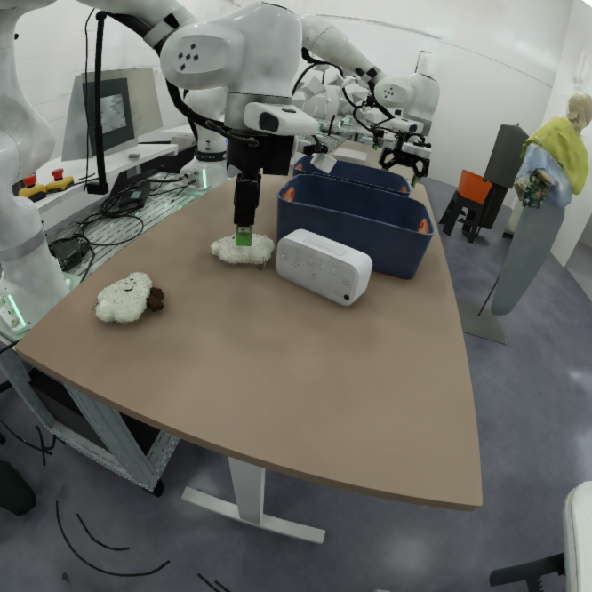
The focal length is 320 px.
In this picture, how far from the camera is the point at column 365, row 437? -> about 292 mm
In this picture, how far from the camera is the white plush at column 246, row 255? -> about 501 mm
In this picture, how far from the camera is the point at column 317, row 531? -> about 856 mm
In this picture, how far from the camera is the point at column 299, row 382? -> about 340 mm
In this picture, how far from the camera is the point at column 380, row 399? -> about 332 mm
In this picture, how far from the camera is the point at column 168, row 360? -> about 343 mm
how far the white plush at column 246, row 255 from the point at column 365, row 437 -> about 325 mm
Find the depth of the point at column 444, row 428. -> about 306 mm
